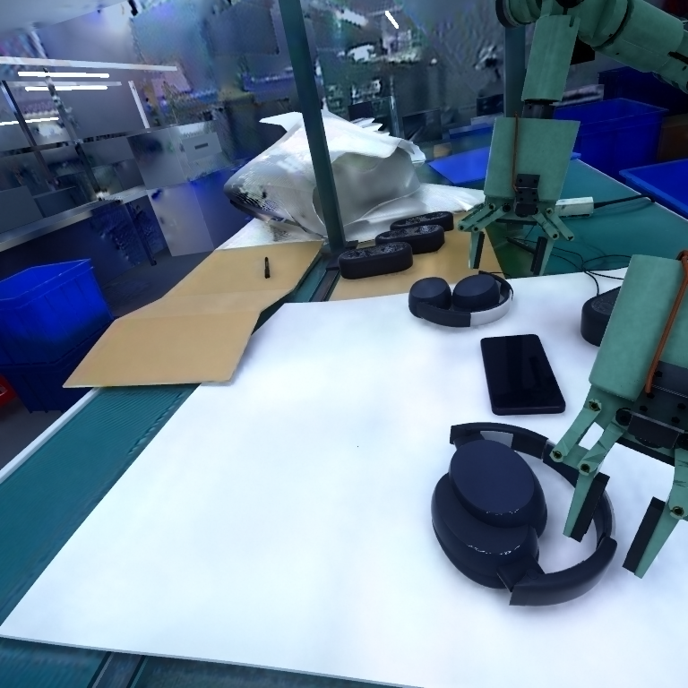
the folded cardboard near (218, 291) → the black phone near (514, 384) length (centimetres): 74.4
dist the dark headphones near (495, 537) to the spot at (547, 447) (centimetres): 12.1
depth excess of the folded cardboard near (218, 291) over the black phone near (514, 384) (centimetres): 51.1
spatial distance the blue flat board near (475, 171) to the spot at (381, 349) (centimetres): 134.1
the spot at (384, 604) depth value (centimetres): 34.2
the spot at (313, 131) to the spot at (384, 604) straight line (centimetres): 101.1
